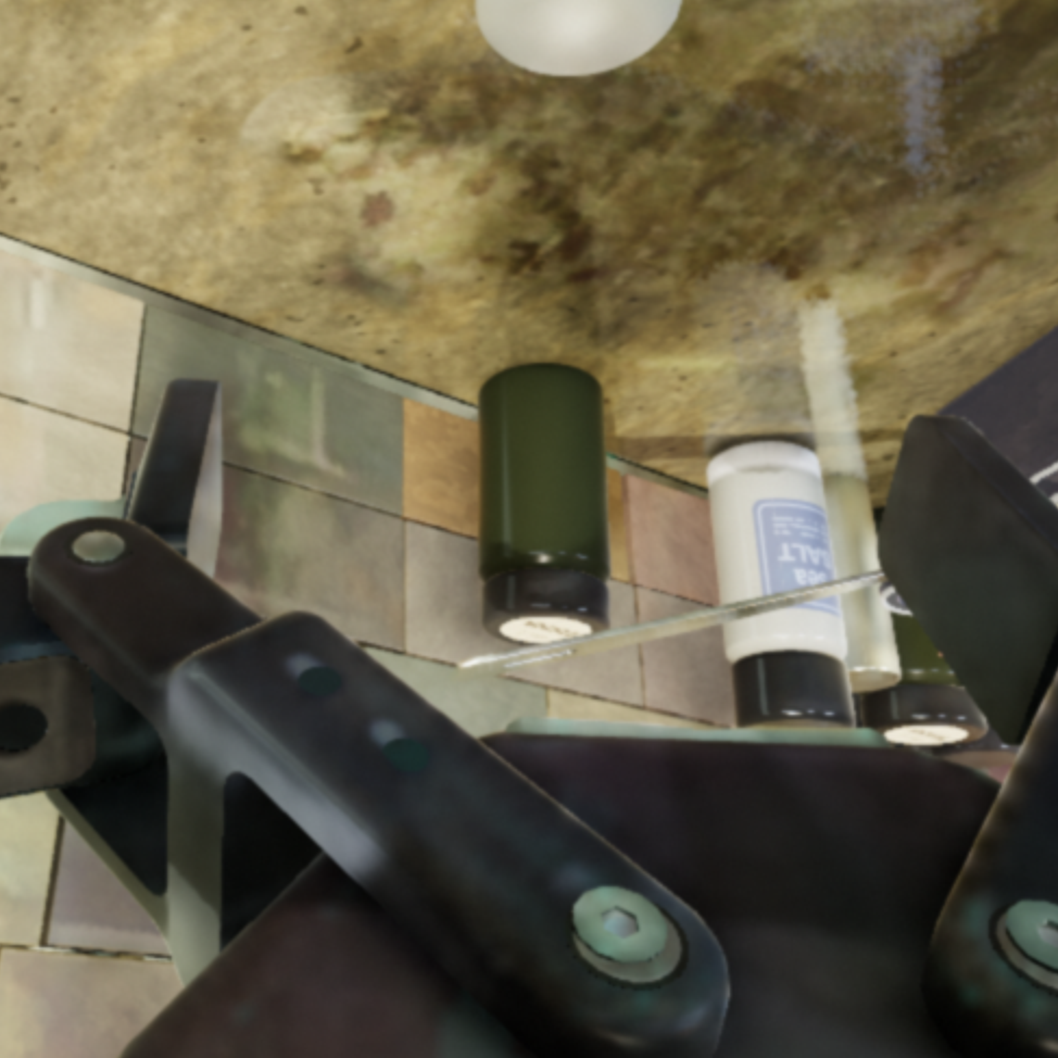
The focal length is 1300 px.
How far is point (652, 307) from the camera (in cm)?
41.8
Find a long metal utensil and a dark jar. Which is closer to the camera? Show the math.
Long metal utensil: pixel (644, 628), depth ≈ 36.6 cm
Dark jar: pixel (552, 489), depth ≈ 42.4 cm
Depths: 36.6 < 42.4
Closer to the camera: long metal utensil
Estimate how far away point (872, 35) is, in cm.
31.1
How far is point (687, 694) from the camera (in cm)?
48.2
